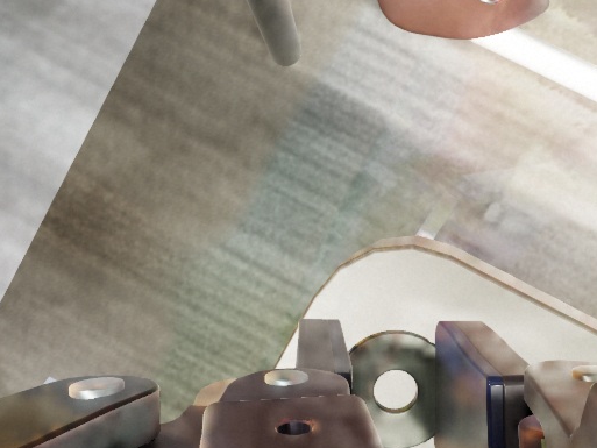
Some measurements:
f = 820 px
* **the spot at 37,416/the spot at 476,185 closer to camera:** The spot at 37,416.
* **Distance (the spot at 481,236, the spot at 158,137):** 16.6 inches.
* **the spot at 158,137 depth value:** 40.7 inches.
